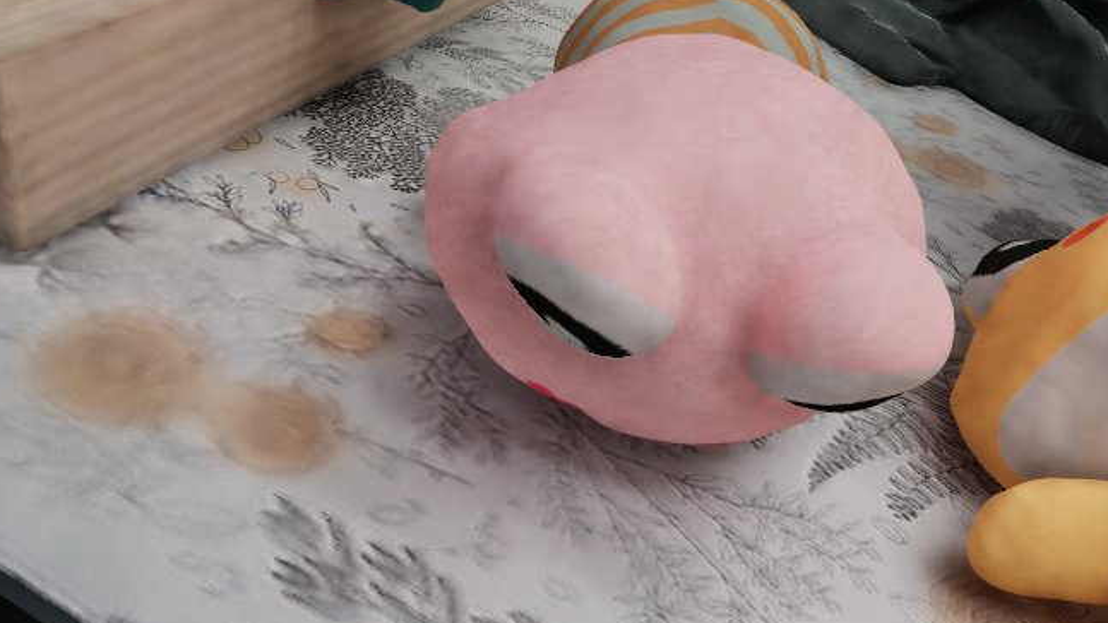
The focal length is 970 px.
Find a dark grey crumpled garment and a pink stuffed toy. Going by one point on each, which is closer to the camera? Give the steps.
Dark grey crumpled garment: pixel (994, 33), depth ~ 45.6 cm
Pink stuffed toy: pixel (667, 158), depth ~ 18.2 cm
Depths: 18.2 < 45.6
Closer to the camera: pink stuffed toy
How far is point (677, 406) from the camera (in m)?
0.197
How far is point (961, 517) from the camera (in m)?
0.248
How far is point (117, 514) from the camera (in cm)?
19.8
